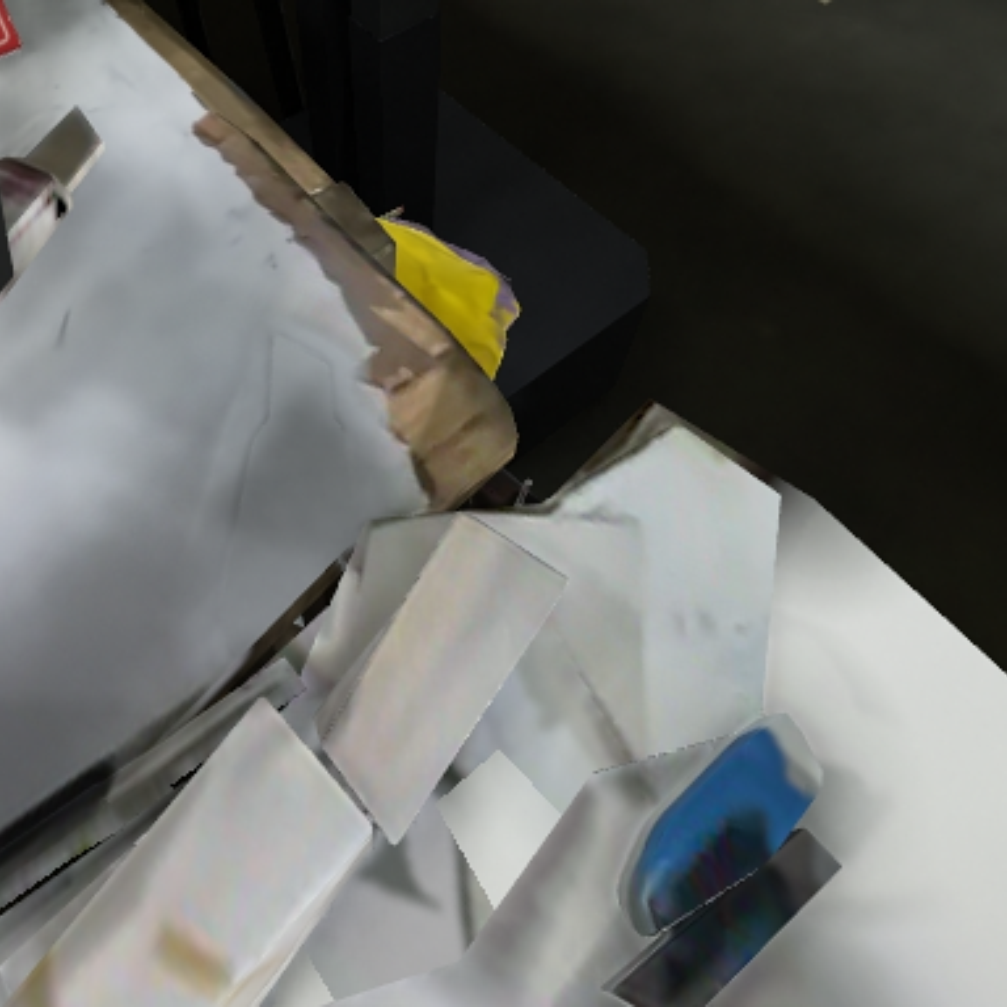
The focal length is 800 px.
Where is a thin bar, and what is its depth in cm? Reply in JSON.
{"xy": [64, 837], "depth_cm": 18.8}
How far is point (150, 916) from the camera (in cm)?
14.7
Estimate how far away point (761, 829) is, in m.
0.180
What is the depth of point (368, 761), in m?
0.166
